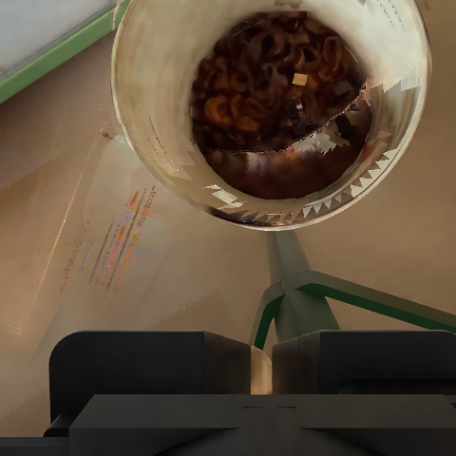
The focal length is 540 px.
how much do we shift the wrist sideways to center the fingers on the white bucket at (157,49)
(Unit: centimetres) left 9.6 centimetres
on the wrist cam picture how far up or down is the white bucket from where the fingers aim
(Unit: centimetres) up 17.5 centimetres
